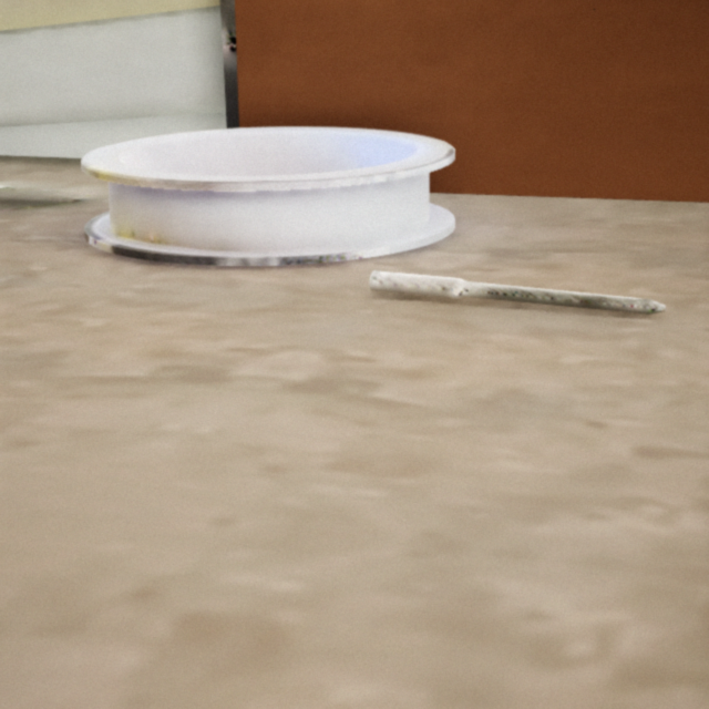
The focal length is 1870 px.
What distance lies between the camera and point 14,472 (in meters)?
0.24

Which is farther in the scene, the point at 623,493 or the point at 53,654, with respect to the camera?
the point at 623,493

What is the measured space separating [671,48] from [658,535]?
0.22 meters

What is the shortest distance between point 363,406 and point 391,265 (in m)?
0.10

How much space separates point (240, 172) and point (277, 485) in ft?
0.64

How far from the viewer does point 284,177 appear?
0.36 meters

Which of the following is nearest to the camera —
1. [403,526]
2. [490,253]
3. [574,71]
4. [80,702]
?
[80,702]

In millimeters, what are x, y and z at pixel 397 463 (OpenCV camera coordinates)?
(5, 14, 241)

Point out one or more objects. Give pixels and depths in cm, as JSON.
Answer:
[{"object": "white spool", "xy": [295, 213], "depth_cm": 36.1}, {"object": "thin metal rod", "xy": [445, 289], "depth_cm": 32.7}]

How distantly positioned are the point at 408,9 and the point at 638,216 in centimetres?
7.3

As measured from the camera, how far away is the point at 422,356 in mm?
293

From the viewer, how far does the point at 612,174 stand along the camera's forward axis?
424 mm

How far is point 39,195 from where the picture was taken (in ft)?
1.45

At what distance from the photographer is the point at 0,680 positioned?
0.20m

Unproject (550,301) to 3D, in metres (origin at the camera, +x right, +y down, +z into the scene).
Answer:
(0.033, -0.009, 0.321)

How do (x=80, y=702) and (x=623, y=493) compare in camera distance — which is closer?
(x=80, y=702)

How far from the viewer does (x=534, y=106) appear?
0.42 meters

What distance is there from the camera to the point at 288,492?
0.23 meters
